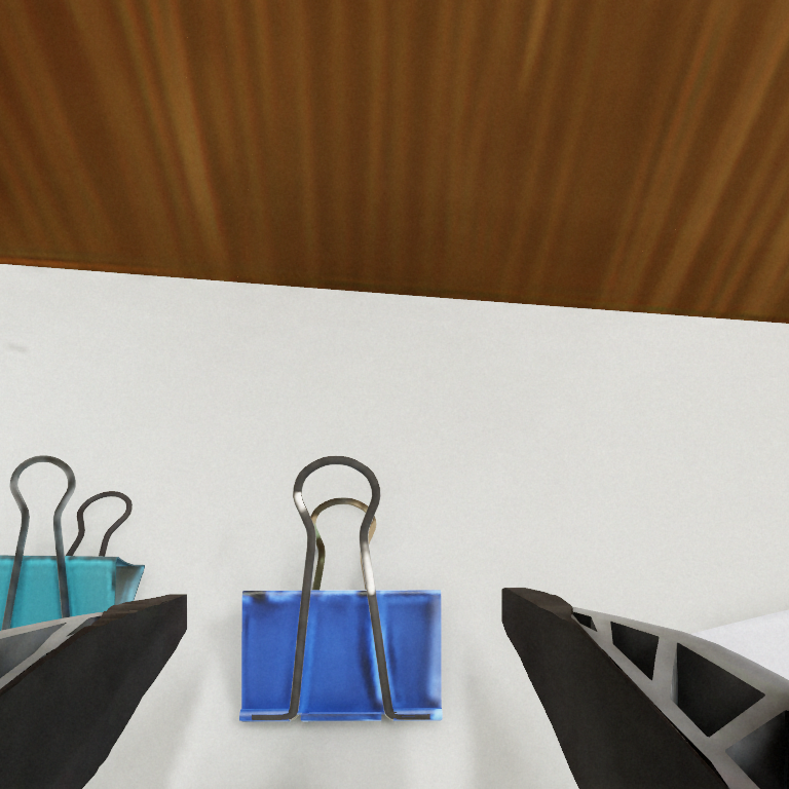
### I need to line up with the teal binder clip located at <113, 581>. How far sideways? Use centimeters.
6.7 left

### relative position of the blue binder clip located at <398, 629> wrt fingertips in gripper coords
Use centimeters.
1.2 right, 1.0 down, 2.1 forward

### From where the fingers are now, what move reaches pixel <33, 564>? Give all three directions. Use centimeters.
8.9 left, 0.3 up, 3.2 forward

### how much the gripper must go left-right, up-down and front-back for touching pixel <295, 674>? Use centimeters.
1.4 left, 2.0 down, 1.9 forward

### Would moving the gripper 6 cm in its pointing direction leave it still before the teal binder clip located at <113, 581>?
nope

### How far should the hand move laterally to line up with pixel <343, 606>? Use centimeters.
0.2 left

